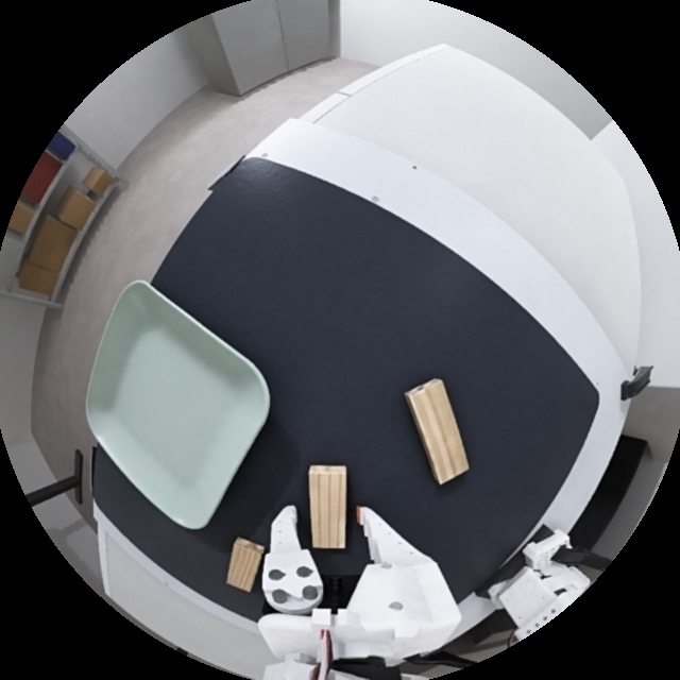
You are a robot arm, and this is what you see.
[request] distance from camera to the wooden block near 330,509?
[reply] around 12.2 centimeters
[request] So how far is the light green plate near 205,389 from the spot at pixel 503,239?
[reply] around 23.5 centimeters
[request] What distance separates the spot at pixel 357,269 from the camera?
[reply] around 14.1 centimeters
